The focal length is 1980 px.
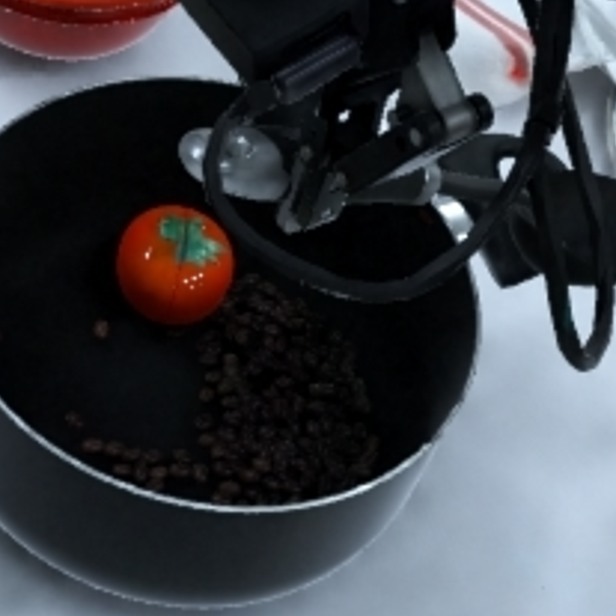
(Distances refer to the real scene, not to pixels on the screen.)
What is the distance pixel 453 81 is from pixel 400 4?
0.096ft

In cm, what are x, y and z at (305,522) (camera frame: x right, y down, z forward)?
(-0.1, 8.8, 81.5)

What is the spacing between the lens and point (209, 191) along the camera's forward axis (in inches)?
18.75

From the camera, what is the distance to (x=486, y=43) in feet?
3.620

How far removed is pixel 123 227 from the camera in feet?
3.277

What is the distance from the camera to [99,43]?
1.045 metres

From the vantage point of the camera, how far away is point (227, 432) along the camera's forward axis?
93.7 centimetres

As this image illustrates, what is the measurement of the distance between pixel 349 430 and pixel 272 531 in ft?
0.488

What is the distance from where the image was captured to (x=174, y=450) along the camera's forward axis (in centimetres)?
93.5

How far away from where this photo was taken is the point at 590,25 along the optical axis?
1121 millimetres

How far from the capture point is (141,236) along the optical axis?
955mm

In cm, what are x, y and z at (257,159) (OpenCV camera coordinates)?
(-1.7, -4.9, 65.1)
